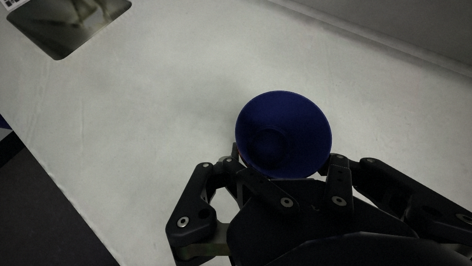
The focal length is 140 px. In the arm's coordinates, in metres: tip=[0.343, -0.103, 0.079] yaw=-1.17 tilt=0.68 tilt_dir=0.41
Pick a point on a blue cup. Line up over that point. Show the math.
Blue cup: at (288, 129)
Where the gripper would land: (267, 148)
Offset right in the picture ≈ 0.024 m
Offset up in the picture ≈ 0.017 m
Picture right, in the arm's axes = (cos(yaw), sin(yaw)) = (cos(-1.17), sin(-1.17)) = (0.390, -0.921)
Picture up, in the arm's axes = (-sin(yaw), cos(yaw)) = (0.921, 0.390)
Move = offset right × picture right + offset up × picture up = 0.024 × (0.390, -0.921) + 0.017 × (0.921, 0.390) = (0.025, -0.015) m
Goal = tip + move = (0.343, -0.103) + (0.025, -0.015) = (0.368, -0.118) m
Distance to move = √(0.025² + (-0.015)²) = 0.029 m
Lined up before moving (within 0.02 m)? 0.029 ≥ 0.02, so no
